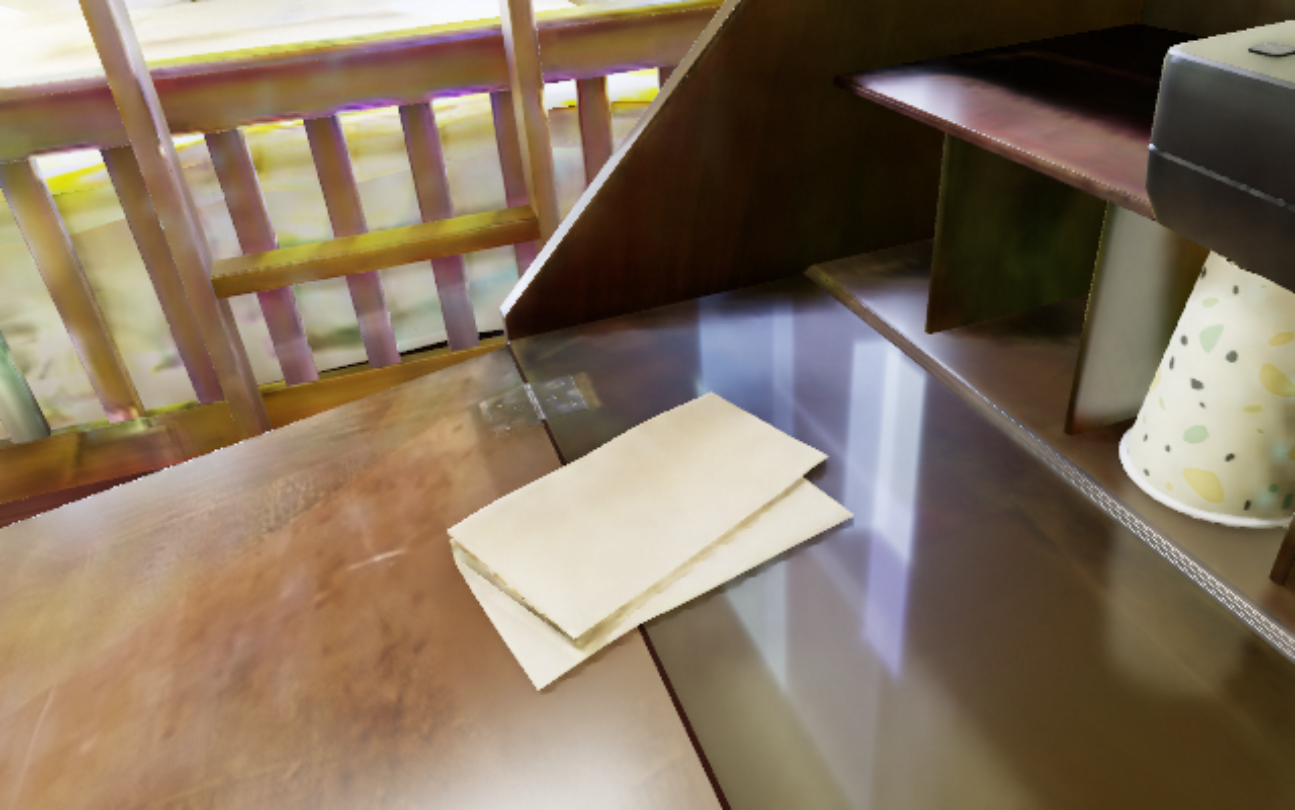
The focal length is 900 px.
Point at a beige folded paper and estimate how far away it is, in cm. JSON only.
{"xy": [531, 574], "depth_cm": 39.8}
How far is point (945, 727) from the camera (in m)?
0.328
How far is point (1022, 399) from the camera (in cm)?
49.1
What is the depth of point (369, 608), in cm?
42.4
